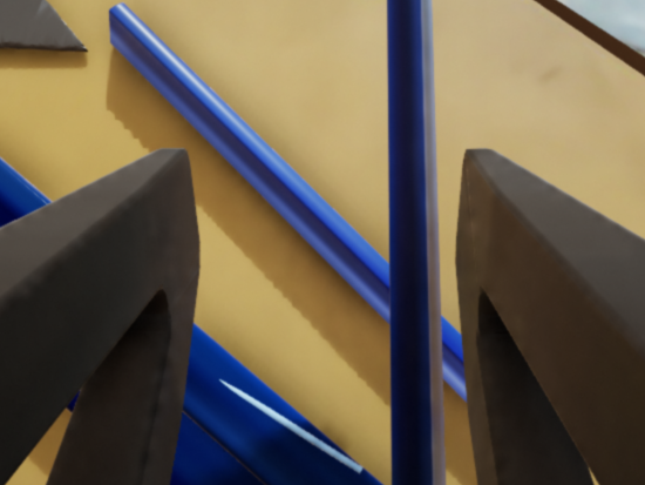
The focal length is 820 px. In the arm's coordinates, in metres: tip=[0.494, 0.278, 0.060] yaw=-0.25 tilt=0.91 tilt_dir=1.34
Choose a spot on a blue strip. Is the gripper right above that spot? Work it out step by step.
Blue strip: at (282, 452)
Where the gripper would land: (347, 322)
Offset right in the picture ≈ -0.012 m
Offset up in the picture ≈ -0.026 m
Picture right, in the arm's axes = (cos(yaw), sin(yaw)) = (cos(-0.25), sin(-0.25)) = (0.969, -0.247)
Picture up, in the arm's axes = (-sin(yaw), cos(yaw)) = (0.247, 0.969)
Move = offset right · picture right + offset up · picture up = -0.012 · (0.969, -0.247) + (-0.026) · (0.247, 0.969) = (-0.018, -0.022) m
Goal = tip + move = (0.494, 0.278) + (-0.018, -0.022) = (0.476, 0.256) m
Distance to move = √((-0.018)² + (-0.022)²) = 0.028 m
Lined up (within 0.02 m)? 0.028 ≥ 0.02, so no
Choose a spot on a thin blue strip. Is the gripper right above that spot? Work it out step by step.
Thin blue strip: at (260, 157)
Where the gripper would land: (347, 322)
Offset right in the picture ≈ -0.018 m
Offset up in the picture ≈ 0.031 m
Picture right, in the arm's axes = (cos(yaw), sin(yaw)) = (cos(-0.25), sin(-0.25)) = (0.969, -0.247)
Picture up, in the arm's axes = (-sin(yaw), cos(yaw)) = (0.247, 0.969)
Move = offset right · picture right + offset up · picture up = -0.018 · (0.969, -0.247) + 0.031 · (0.247, 0.969) = (-0.010, 0.034) m
Goal = tip + move = (0.494, 0.278) + (-0.010, 0.034) = (0.484, 0.312) m
Distance to move = √((-0.010)² + 0.034²) = 0.035 m
Lined up (within 0.02 m)? 0.035 ≥ 0.02, so no
